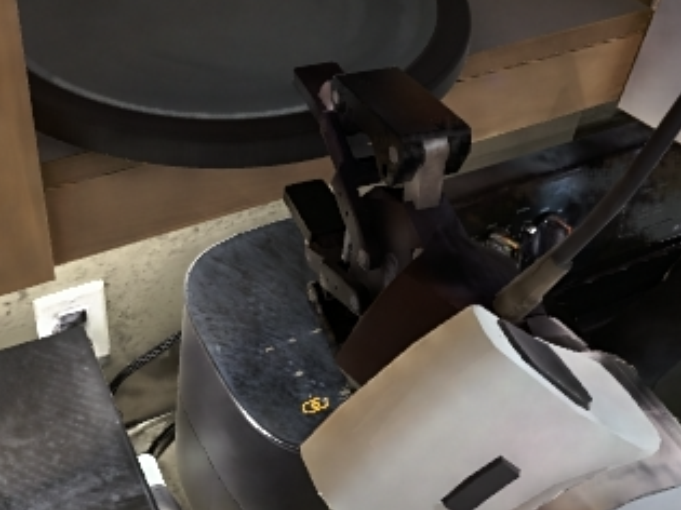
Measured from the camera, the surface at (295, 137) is 39.1 centimetres away.
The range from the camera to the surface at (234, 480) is 80.3 centimetres.
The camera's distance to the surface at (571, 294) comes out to 111.7 centimetres.
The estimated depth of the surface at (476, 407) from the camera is 21.5 centimetres.
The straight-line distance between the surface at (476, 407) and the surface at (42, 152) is 25.8 centimetres.
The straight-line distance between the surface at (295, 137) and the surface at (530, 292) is 15.8 centimetres.
